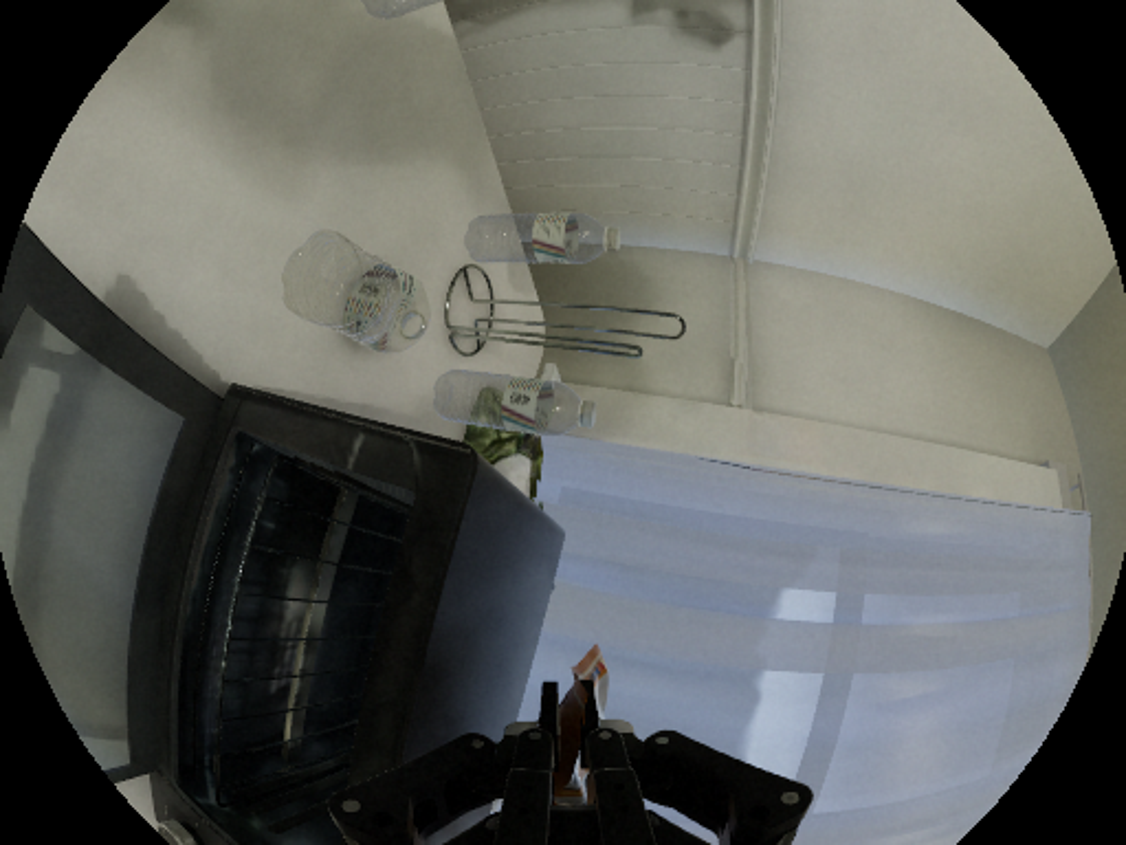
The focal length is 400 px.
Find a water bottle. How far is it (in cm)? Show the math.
Pixel: (462, 399)
Edge pixels: (503, 428), (510, 376)
Apparent size = √((510 - 503)² + (428 - 376)²) = 52 px
True size ≈ 5.9 cm
Distance from the camera = focal length × true size / apparent size = 400 × 5.9 / 52 = 45.4 cm
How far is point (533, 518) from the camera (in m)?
0.239
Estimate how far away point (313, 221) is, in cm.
24.4
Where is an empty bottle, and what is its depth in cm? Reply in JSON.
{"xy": [328, 295], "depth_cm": 20.4}
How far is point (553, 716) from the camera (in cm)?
11.8
